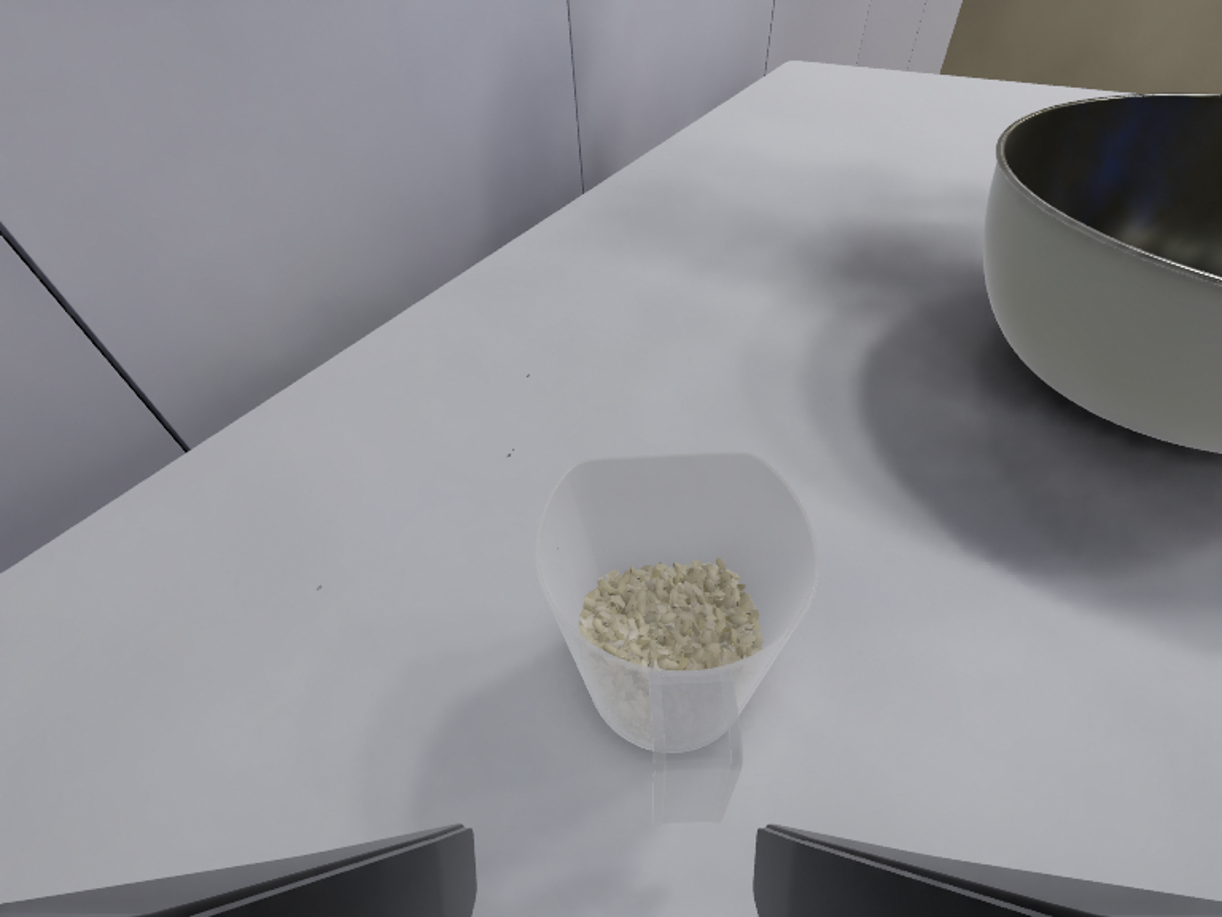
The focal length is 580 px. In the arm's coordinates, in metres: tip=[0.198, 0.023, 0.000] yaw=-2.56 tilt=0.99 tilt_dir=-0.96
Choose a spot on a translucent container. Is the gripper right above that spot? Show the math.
Translucent container: at (653, 567)
Spot straight below the gripper: below the picture
Offset right in the picture ≈ 0.011 m
Offset up in the picture ≈ 0.091 m
Picture right, in the arm's axes = (cos(yaw), sin(yaw)) = (cos(-2.56), sin(-2.56)) = (-0.836, -0.549)
Picture up, in the arm's axes = (-sin(yaw), cos(yaw)) = (0.549, -0.836)
Move = offset right × picture right + offset up × picture up = 0.011 × (-0.836, -0.549) + 0.091 × (0.549, -0.836) = (0.041, -0.082) m
New position = tip + move = (0.198, 0.023) + (0.041, -0.082) = (0.239, -0.059) m
Distance to move = √(0.041² + (-0.082)²) = 0.092 m
Lined up (within 0.02 m)? 0.092 ≥ 0.02, so no
